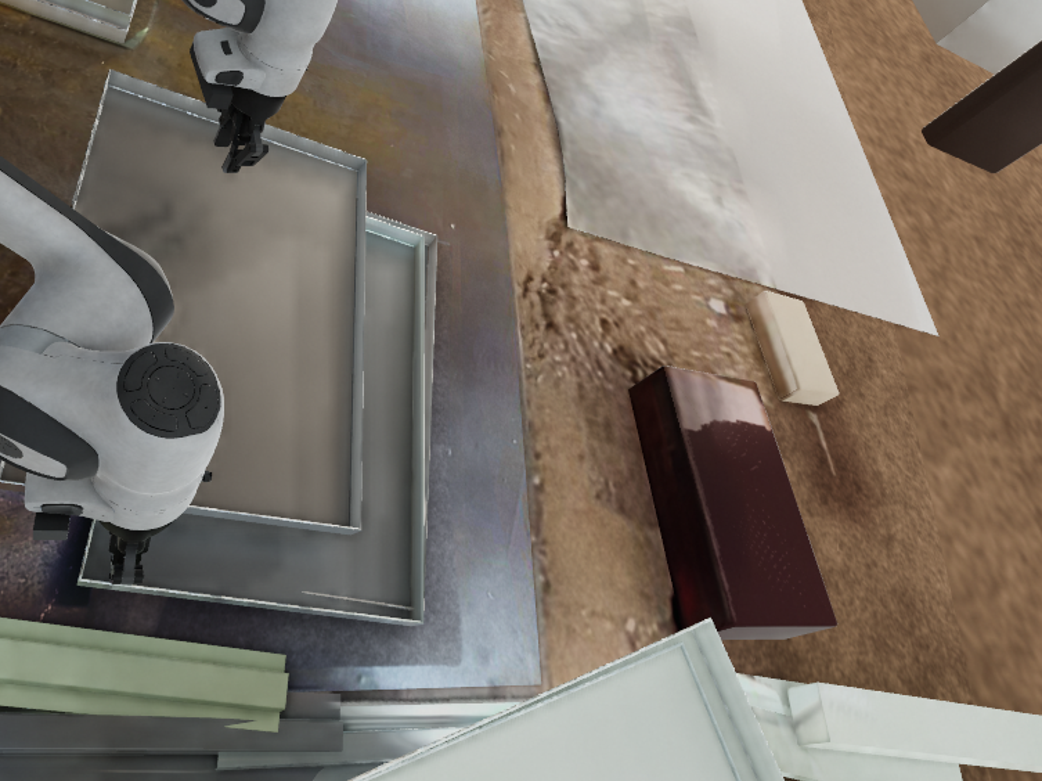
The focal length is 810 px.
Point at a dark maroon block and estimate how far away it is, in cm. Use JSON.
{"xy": [699, 434], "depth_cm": 130.8}
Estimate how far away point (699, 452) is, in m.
1.287
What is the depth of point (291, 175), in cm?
125.7
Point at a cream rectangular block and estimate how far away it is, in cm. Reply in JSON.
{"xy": [778, 339], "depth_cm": 163.1}
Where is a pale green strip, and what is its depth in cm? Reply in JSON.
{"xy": [245, 688], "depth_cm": 89.5}
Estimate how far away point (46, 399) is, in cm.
54.1
